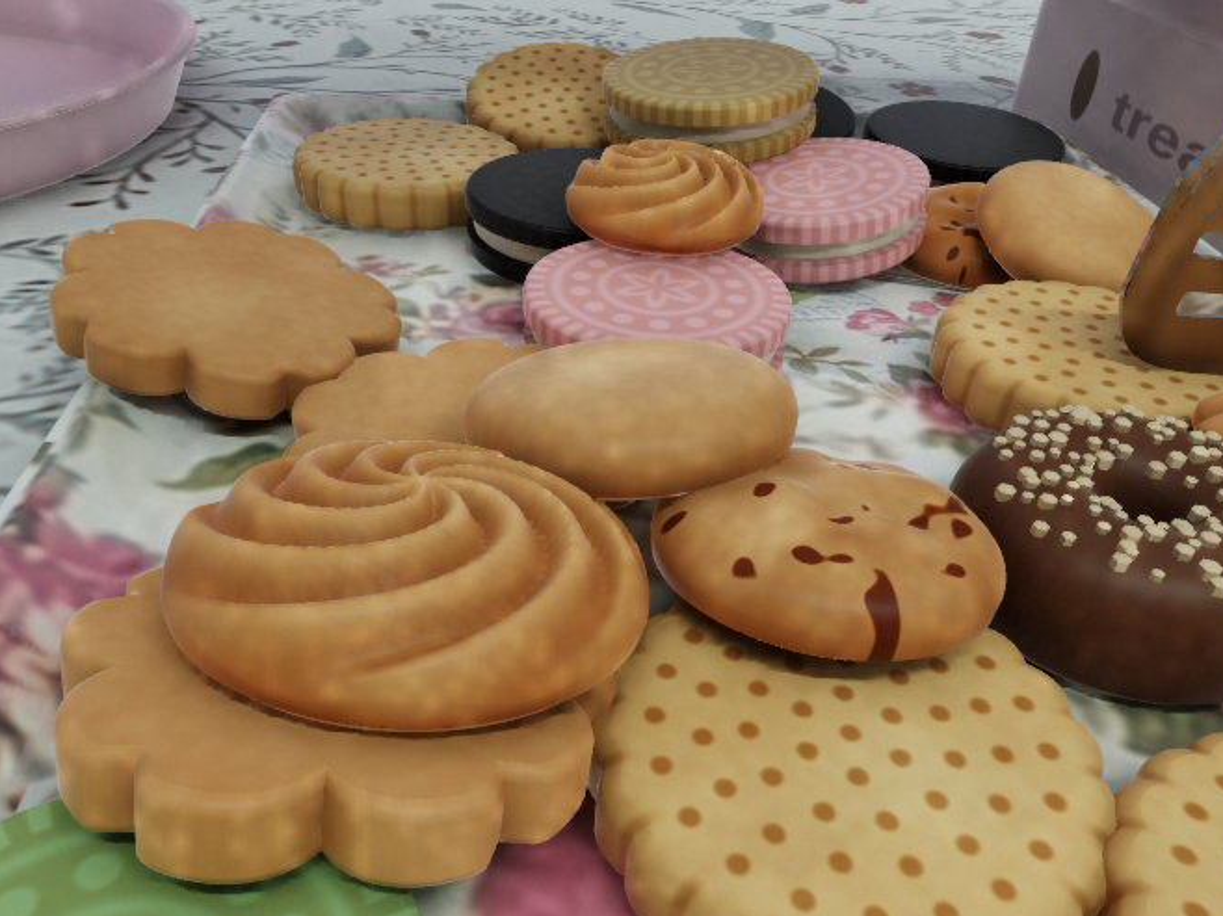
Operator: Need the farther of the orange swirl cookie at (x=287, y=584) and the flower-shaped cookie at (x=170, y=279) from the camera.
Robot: The flower-shaped cookie is further.
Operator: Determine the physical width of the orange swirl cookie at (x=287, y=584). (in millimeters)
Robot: I'd estimate 44 mm.
